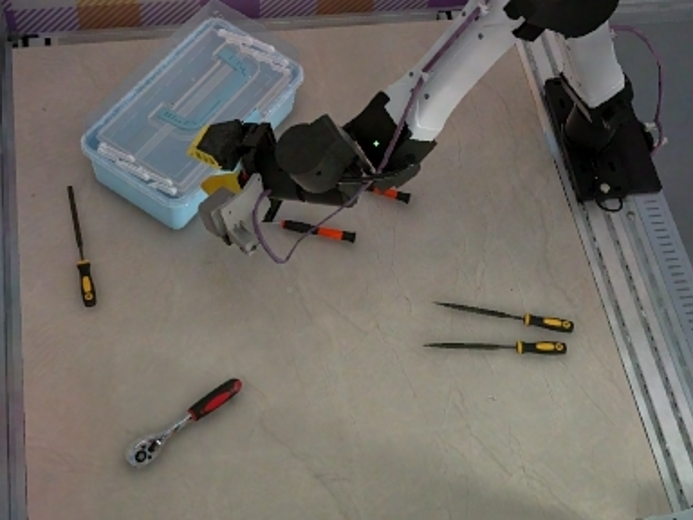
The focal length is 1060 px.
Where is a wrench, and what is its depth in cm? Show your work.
Pixel: (222, 392)
Edges: (128, 461), (238, 379)
Apparent size = √((238 − 128)² + (461 − 379)²) = 137 px
True size ≈ 15.1 cm
Distance from the camera = focal length × true size ÷ apparent size = 1060 × 15.1 ÷ 137 = 116.8 cm
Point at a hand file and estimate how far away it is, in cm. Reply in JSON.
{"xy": [89, 295], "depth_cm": 123.9}
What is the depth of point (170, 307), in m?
1.254
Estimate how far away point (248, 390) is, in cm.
121.0
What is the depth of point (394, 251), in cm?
132.5
